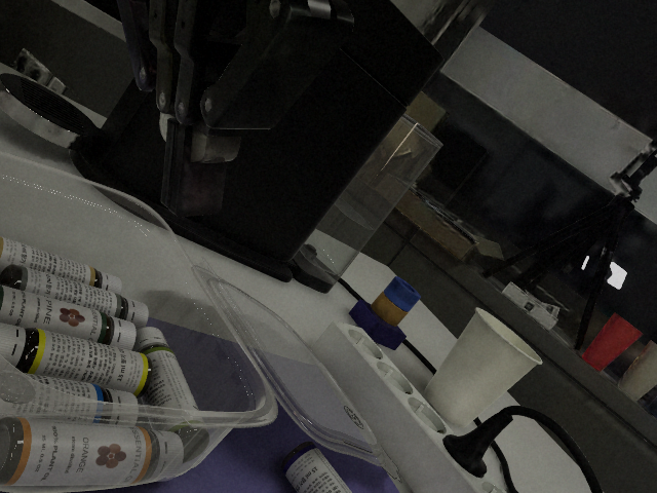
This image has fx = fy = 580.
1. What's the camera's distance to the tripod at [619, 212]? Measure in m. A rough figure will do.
1.6 metres
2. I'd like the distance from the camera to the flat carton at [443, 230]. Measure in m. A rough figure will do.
1.6 metres
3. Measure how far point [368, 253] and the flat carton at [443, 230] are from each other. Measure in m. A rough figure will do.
0.2 metres
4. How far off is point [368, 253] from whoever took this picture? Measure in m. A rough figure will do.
1.7 metres
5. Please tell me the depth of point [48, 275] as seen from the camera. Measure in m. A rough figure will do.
0.3 metres
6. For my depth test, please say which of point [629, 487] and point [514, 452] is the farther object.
point [629, 487]
